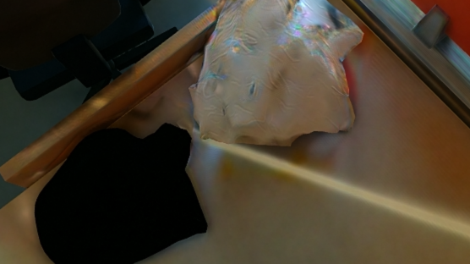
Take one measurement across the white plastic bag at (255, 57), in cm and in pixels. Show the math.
Actual span: about 25.9 cm
Endpoints: (203, 52), (343, 66)
Apparent span = sqrt((343 - 203)^2 + (66 - 52)^2) = 141 px
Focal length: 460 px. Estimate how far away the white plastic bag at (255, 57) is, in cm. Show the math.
Distance = focal length * actual span / apparent span = 460 * 25.9 / 141 = 84.5 cm
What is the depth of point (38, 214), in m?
0.89
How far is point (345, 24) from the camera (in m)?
0.85
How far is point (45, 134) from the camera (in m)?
0.86
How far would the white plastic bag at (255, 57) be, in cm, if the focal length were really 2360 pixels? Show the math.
Distance = focal length * actual span / apparent span = 2360 * 25.9 / 141 = 433.5 cm
